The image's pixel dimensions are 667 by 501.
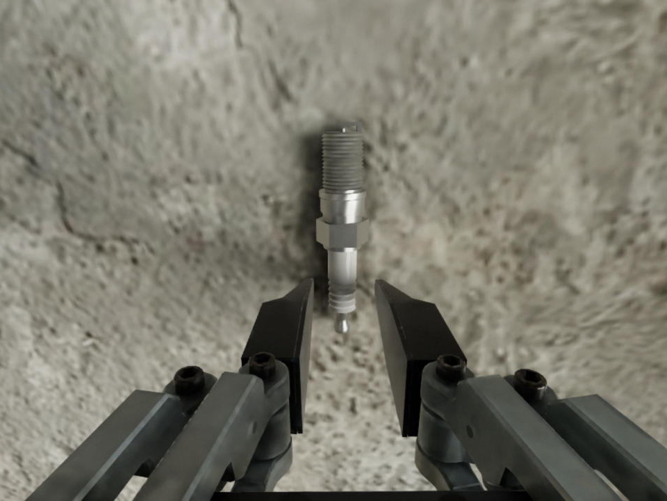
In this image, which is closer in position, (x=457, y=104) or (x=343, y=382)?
(x=457, y=104)

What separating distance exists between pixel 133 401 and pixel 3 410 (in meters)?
0.173

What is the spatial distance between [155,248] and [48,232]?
0.041m

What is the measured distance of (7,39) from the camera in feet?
0.388

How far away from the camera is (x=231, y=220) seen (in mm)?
138

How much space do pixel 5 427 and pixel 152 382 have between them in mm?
77

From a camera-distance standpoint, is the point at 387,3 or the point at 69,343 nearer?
the point at 387,3

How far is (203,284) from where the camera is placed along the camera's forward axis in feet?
0.479

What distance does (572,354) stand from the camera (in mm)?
157

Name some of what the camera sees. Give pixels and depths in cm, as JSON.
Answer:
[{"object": "spark plug", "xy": [338, 204], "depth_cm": 12.1}]

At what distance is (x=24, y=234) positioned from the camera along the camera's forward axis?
0.139m

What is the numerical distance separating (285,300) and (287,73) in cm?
7.5

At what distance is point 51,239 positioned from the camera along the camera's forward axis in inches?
5.51

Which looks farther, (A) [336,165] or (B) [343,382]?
(B) [343,382]

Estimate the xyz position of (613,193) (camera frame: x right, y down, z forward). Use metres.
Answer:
(0.100, -0.021, 0.136)

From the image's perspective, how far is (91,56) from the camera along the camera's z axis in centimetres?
12.0

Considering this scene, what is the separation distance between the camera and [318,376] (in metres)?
0.160

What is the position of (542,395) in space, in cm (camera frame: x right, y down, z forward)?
(3.6, 2.5, 6.5)
